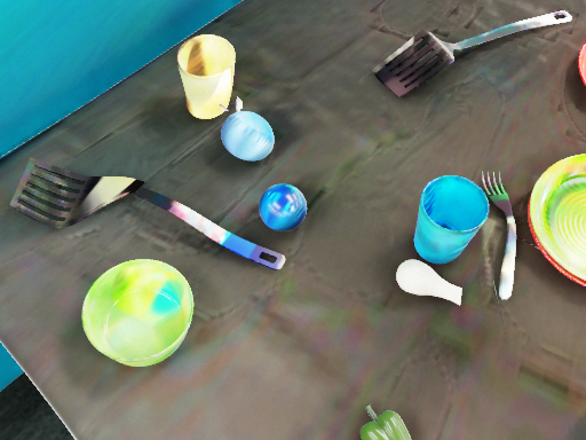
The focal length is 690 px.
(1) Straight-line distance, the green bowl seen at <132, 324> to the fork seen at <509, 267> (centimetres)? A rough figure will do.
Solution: 44 cm
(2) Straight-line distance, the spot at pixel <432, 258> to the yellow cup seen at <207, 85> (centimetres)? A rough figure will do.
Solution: 35 cm
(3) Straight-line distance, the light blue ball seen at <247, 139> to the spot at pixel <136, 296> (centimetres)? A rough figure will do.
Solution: 23 cm
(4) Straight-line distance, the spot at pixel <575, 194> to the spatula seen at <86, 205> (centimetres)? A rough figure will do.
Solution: 60 cm
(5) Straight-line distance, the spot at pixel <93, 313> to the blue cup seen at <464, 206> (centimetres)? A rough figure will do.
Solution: 43 cm
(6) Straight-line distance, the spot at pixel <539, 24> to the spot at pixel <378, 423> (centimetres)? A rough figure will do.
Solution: 66 cm
